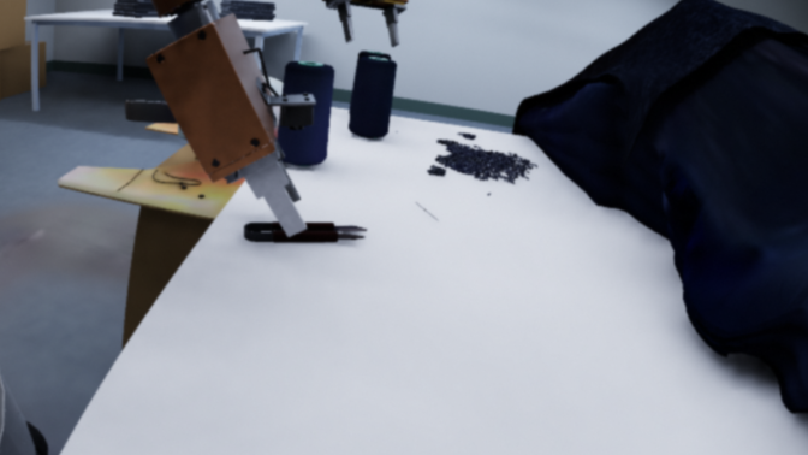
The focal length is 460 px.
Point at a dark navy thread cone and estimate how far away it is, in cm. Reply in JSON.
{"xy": [370, 104], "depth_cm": 64.0}
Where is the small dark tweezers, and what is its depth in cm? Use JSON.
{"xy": [269, 235], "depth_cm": 34.3}
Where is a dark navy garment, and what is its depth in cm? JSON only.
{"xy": [660, 51], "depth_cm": 51.8}
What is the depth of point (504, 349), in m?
0.273
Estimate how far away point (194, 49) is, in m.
0.218
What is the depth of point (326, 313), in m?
0.278
